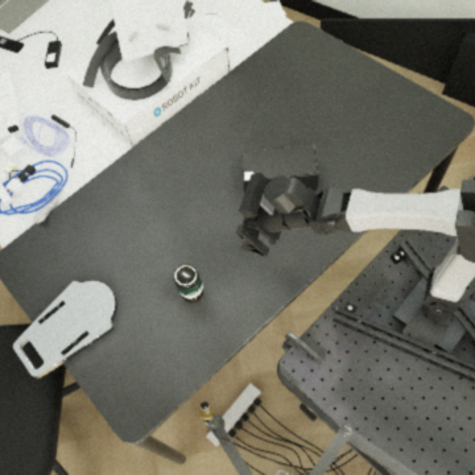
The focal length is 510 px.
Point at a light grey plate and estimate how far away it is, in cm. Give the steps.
Position in the image: (67, 329)
Edge pixels: (18, 355), (113, 293)
Size in the image = √((113 - 18)² + (355 - 293)²) = 113 px
Real size ≈ 28.5 cm
Depth = focal length · real size / size in the image = 510 · 28.5 / 113 = 128.6 cm
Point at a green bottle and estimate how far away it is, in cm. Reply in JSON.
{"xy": [191, 283], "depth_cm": 122.1}
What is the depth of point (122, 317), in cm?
133.4
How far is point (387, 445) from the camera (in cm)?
109.5
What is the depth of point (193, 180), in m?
1.50
